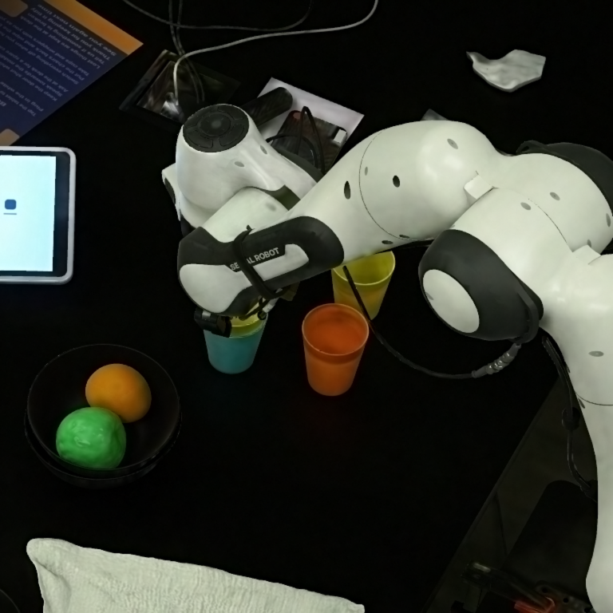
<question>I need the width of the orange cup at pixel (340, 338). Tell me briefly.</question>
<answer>Something like 0.2 feet.</answer>
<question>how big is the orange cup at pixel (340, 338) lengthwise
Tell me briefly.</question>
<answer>Maybe 0.4 feet.</answer>
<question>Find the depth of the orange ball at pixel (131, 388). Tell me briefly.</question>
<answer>Estimated at 9.2 feet.</answer>
